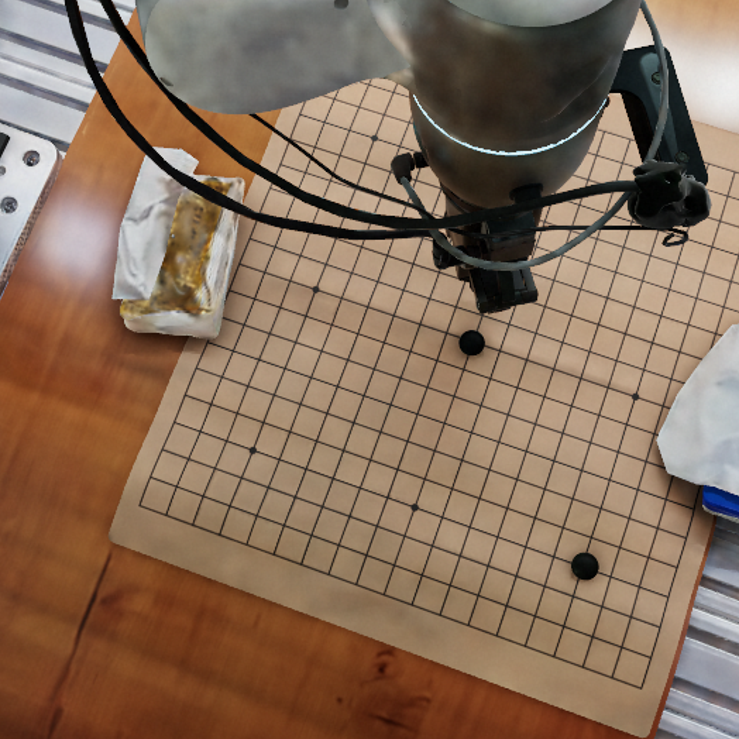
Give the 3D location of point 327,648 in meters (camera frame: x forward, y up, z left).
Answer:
(0.791, -0.213, 0.032)

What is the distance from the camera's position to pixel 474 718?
0.77m

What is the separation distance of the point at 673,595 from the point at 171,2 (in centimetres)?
57.8

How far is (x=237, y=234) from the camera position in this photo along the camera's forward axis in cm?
86.2

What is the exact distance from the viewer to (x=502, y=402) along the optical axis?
0.82 meters

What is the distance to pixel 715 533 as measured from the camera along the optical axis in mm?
807

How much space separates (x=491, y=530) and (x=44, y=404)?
37.4 cm

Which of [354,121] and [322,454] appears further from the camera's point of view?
[354,121]

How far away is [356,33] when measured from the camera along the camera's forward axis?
0.42 m

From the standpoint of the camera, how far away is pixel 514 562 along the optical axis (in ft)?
2.59

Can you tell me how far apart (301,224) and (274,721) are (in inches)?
16.28

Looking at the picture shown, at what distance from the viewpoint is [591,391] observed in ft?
2.68

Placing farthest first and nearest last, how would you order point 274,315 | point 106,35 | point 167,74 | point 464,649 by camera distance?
1. point 106,35
2. point 274,315
3. point 464,649
4. point 167,74

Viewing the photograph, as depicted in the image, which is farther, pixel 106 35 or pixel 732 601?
pixel 106 35

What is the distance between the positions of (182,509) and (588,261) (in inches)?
15.06

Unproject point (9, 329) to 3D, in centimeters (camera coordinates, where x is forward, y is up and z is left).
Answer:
(86.1, 3.3, 29.8)

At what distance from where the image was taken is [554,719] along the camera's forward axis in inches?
30.33

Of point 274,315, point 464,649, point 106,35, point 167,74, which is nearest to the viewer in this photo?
point 167,74

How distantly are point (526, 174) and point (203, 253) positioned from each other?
0.40 meters

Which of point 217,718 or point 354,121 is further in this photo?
point 354,121

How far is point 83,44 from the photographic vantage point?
47.3 cm

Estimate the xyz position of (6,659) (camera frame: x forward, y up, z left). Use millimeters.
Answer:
(801, -223, 280)

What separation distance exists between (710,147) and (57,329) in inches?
22.28
